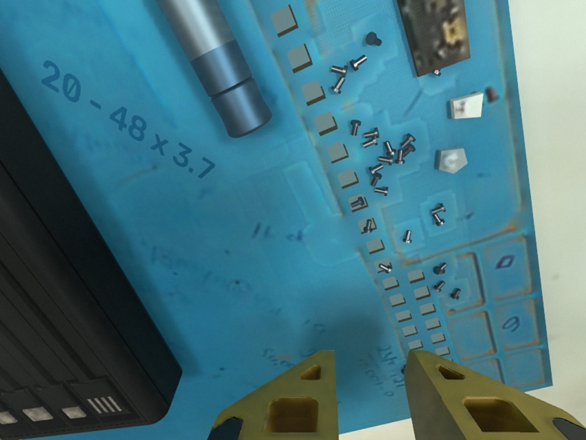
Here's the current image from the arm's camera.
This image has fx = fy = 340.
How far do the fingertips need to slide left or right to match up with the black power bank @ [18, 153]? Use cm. 8.8 cm left, approximately.
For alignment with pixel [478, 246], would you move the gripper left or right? Pixel [478, 246]? right.
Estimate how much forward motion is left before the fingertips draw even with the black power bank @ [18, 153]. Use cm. Close to 1.4 cm.
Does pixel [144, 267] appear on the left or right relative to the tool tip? My answer: left.
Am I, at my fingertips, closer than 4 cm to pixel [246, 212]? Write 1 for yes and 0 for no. 0
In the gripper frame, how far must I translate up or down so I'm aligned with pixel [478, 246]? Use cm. It's 2.3 cm up in the gripper's frame.
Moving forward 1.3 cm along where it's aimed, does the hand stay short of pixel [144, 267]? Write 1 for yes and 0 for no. 1
